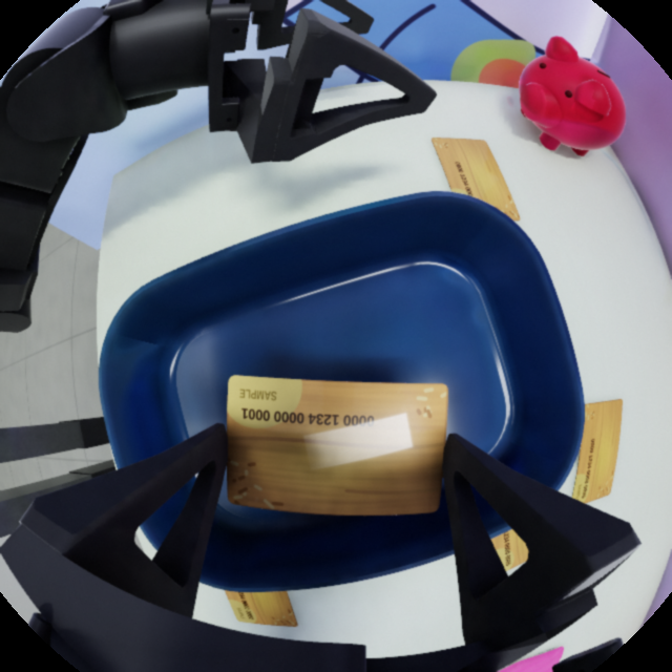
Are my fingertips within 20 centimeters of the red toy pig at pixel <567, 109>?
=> no
